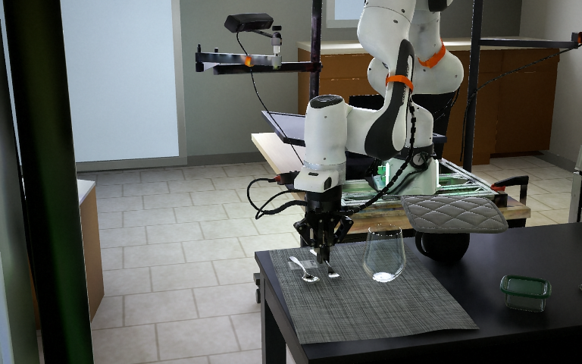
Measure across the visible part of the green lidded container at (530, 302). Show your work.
Physical size ≈ 7.2 cm
Edges: (504, 300), (544, 306)
Size in the image = sqrt((544 - 504)^2 + (306 - 300)^2) = 40 px
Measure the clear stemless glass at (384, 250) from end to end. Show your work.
Physical size ≈ 12.2 cm
Edges: (384, 224), (384, 281)
Size in the image = 281 - 224 = 57 px
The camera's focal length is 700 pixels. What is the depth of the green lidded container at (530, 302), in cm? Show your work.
Depth = focal length * physical size / size in the image = 700 * 7.2 / 40 = 126.0 cm
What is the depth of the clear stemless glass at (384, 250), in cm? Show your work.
Depth = focal length * physical size / size in the image = 700 * 12.2 / 57 = 149.8 cm
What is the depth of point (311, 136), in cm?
140.9
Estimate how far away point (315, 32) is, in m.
2.019
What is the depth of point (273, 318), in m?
1.616
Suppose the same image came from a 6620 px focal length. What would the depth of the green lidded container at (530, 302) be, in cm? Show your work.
Depth = focal length * physical size / size in the image = 6620 * 7.2 / 40 = 1191.6 cm
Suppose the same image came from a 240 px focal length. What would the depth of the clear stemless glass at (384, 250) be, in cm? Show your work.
Depth = focal length * physical size / size in the image = 240 * 12.2 / 57 = 51.4 cm
